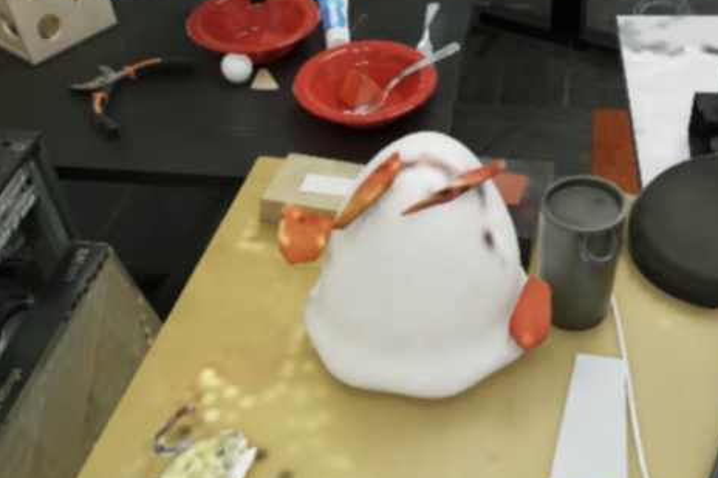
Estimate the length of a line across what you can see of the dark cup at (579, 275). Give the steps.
Actual size ≈ 15.0 cm
Endpoints: (577, 330), (585, 174)
Size in the image = sqrt((585 - 577)^2 + (330 - 174)^2) = 156 px
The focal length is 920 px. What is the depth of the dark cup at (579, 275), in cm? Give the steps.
Distance = focal length * actual size / size in the image = 920 * 15.0 / 156 = 88.5 cm
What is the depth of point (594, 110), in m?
2.429
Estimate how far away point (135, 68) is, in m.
1.244
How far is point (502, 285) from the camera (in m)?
0.778
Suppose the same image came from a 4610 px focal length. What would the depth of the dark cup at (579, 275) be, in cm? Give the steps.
Distance = focal length * actual size / size in the image = 4610 * 15.0 / 156 = 443.3 cm
